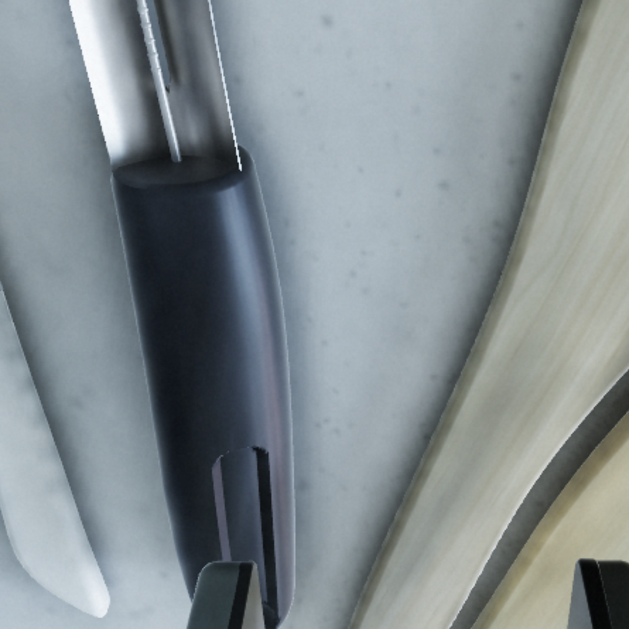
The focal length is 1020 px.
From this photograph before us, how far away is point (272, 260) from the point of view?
180 millimetres

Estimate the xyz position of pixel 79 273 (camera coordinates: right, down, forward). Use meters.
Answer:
(-0.044, -0.007, 0.200)

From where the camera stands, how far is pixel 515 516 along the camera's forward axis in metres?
0.224

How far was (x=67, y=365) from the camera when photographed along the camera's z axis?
212mm

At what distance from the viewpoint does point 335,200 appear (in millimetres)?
187

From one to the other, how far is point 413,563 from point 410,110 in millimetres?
101

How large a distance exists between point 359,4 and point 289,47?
1.4cm

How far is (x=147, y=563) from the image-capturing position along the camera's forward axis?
24.1 cm

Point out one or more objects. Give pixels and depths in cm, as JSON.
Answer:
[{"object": "black handled peeler", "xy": [191, 222], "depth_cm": 16.6}]

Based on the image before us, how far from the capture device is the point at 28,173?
0.190 meters

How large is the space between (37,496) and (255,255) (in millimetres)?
85

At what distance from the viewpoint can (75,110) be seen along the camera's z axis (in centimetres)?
18.3

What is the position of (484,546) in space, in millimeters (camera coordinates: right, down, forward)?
(37, 51, 219)

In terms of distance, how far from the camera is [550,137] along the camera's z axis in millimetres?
170

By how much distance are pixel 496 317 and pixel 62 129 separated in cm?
8.4
